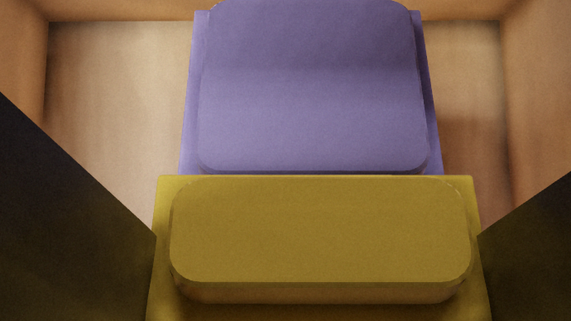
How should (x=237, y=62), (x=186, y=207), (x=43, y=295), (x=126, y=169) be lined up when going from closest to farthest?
(x=43, y=295) → (x=186, y=207) → (x=237, y=62) → (x=126, y=169)

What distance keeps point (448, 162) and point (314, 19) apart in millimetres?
64

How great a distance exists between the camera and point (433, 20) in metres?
0.136

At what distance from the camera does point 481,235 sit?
0.186 feet

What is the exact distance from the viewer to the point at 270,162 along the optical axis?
0.068 meters

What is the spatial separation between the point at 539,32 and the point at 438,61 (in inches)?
0.97

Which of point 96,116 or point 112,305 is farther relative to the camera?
point 96,116

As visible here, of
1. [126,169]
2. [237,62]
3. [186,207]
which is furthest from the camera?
[126,169]

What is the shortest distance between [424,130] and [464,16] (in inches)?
2.91

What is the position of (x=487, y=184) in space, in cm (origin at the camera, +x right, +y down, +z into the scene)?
(4.3, 0.5, 13.0)

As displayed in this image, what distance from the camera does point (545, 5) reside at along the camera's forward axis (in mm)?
112

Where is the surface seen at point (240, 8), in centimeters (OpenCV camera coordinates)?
(-0.6, -2.0, 8.0)

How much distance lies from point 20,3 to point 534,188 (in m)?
0.107

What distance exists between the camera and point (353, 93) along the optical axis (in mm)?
73

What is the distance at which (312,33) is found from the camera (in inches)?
3.05

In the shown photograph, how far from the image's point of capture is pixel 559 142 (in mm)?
107

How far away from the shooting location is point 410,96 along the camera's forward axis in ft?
0.238

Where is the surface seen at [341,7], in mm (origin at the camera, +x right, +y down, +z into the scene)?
(7, -20, 80)

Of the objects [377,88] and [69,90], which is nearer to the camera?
[377,88]

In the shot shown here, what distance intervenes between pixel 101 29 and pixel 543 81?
0.092m

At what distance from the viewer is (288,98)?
72mm

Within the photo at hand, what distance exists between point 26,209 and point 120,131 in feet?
0.337
